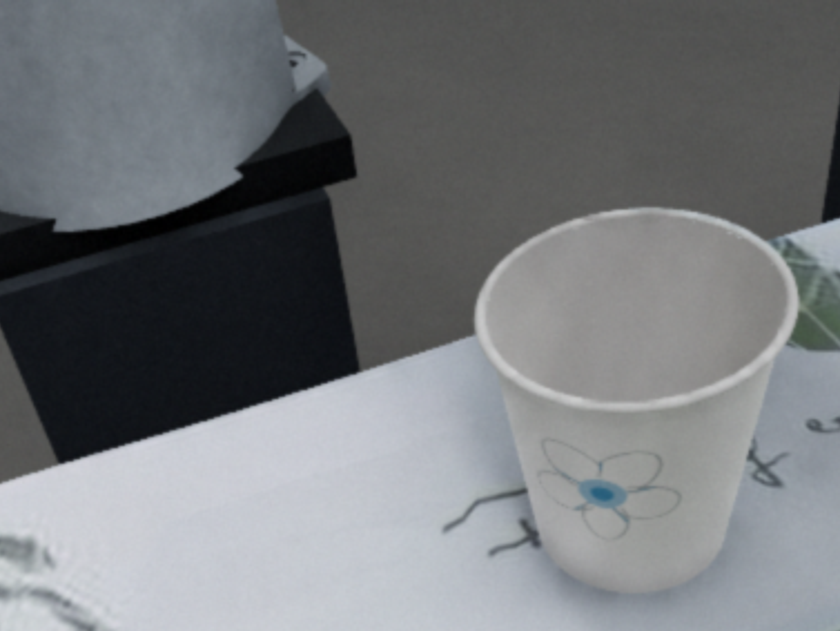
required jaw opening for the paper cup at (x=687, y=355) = 3 inches.
